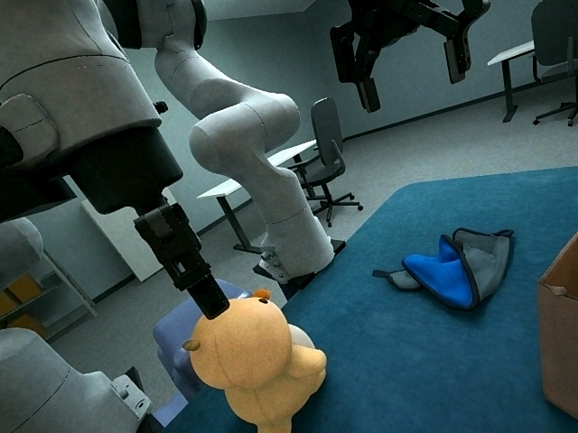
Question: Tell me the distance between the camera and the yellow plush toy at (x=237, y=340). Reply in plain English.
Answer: Maybe 241 mm.

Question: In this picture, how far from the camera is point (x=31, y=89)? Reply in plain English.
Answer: Close to 155 mm.

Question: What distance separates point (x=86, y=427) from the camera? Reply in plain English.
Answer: 338 mm, roughly.

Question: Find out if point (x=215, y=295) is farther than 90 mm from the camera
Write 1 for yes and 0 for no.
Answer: 1

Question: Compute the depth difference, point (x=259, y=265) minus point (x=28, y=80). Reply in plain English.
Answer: About 544 mm further away.

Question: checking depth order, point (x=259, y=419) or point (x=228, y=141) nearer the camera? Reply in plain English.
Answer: Point (x=259, y=419).

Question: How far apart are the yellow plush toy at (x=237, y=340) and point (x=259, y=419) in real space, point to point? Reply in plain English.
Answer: Roughly 120 mm in a straight line.

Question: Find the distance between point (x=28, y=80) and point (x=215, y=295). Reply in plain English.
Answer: ~184 mm

